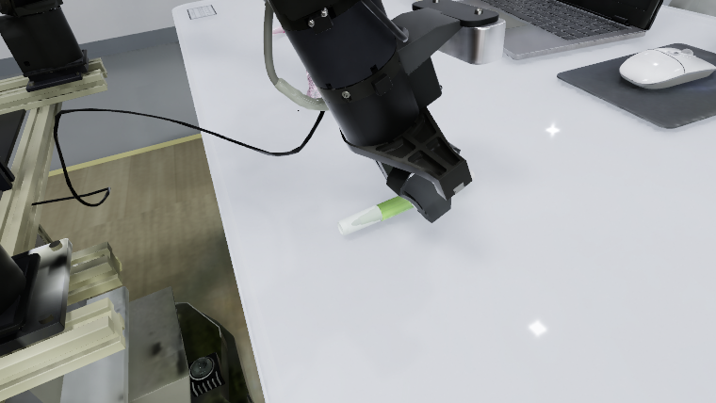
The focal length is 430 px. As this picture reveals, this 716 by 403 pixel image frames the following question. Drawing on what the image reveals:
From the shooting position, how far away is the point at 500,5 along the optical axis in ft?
2.468

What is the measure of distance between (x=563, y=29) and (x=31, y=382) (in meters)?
0.735

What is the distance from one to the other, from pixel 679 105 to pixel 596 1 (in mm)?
320

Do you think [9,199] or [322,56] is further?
[9,199]

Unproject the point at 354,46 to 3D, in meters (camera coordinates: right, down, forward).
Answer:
(-0.002, -0.083, 0.229)

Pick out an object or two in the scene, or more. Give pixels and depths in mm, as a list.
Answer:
- white computer mouse (649, 72): 468 mm

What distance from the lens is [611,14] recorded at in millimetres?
650

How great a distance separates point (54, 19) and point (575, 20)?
820 millimetres

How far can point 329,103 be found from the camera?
0.870 feet

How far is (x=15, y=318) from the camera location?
11.57 inches

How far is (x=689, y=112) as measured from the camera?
432mm

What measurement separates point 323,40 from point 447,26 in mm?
83

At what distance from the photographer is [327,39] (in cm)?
22.4

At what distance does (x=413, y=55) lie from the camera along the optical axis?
259mm

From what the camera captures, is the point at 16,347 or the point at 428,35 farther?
the point at 16,347

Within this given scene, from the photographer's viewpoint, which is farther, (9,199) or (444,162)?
(9,199)

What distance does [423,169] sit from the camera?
0.811 feet

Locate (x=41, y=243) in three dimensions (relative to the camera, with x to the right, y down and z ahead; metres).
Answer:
(-0.561, 0.074, 0.755)
